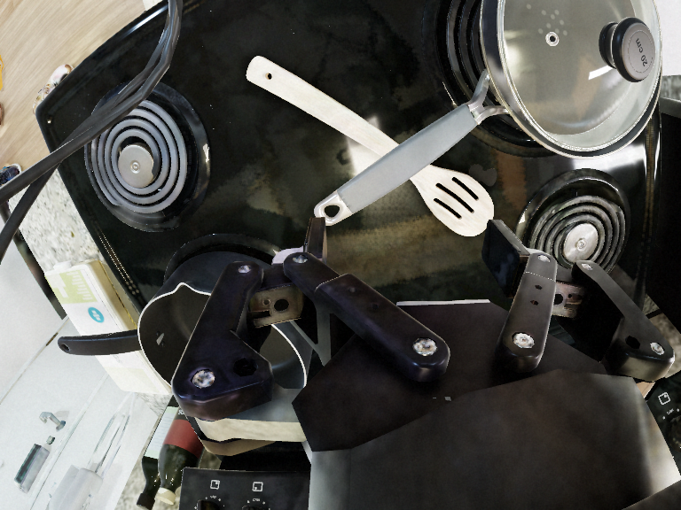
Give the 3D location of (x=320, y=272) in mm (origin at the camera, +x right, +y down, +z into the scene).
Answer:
(-6, 5, 108)

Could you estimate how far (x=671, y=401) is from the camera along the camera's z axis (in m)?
0.253

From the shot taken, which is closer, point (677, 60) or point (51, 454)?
point (677, 60)

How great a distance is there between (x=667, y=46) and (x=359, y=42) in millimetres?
434

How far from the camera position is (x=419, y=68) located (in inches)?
11.28

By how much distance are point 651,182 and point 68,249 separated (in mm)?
908

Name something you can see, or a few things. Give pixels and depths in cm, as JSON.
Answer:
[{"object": "wooden spatula", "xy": [292, 84], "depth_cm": 29.3}, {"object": "pan", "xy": [438, 134], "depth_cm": 23.6}, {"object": "stove burner coil", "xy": [452, 20], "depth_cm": 24.9}]

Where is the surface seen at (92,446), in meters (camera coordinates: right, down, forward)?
(-0.715, 0.554, 0.700)

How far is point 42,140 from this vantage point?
1.227 m

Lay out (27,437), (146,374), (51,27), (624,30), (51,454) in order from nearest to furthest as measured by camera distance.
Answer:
1. (624,30)
2. (146,374)
3. (51,454)
4. (27,437)
5. (51,27)

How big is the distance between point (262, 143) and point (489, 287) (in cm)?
31.4

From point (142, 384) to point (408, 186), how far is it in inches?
22.88

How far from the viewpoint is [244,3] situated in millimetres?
262

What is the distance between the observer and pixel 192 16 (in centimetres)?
26.7

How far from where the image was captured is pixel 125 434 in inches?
27.63

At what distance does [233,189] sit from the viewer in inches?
14.21

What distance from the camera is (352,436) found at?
0.060 m

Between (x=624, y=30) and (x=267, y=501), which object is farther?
(x=267, y=501)
